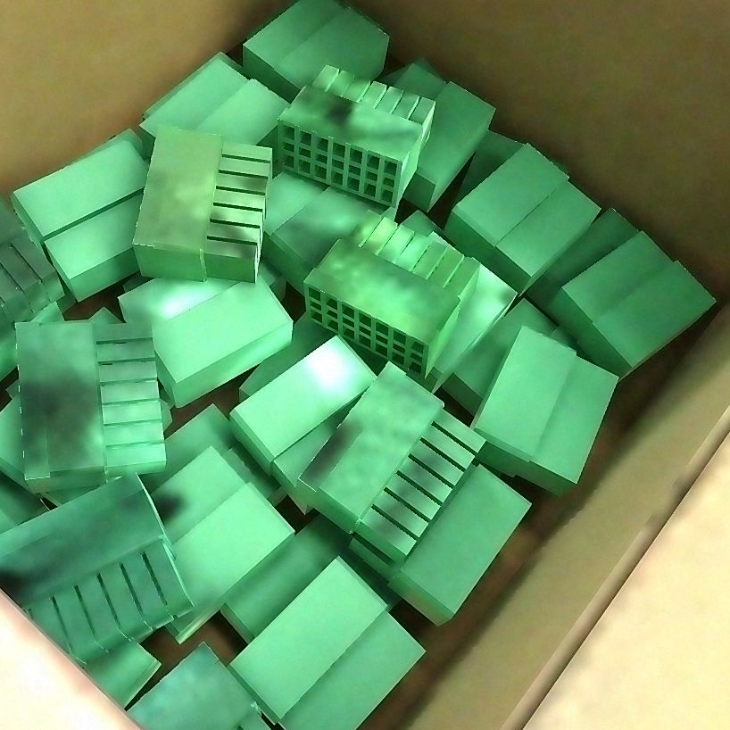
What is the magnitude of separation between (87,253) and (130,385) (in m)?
0.035

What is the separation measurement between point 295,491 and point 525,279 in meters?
0.065

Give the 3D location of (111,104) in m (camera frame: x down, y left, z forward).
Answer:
(-0.057, 0.055, 0.187)

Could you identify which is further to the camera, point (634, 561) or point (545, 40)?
point (545, 40)

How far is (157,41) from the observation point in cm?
18.5

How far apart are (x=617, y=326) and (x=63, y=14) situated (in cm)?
12.0

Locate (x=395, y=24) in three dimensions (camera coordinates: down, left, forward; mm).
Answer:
(-82, -7, 206)

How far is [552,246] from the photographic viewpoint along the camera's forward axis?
0.567 ft

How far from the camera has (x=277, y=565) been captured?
149 mm

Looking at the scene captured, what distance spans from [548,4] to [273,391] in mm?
97

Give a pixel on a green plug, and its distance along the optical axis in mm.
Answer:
[94,427], 133 mm

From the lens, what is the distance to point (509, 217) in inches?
6.79

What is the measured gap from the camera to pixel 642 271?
0.173 metres

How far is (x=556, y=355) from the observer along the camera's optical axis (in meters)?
0.161

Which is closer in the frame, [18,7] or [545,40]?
[18,7]

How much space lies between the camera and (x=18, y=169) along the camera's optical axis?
177 mm

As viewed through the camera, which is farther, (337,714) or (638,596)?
(337,714)

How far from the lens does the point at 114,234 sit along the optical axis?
0.530 feet
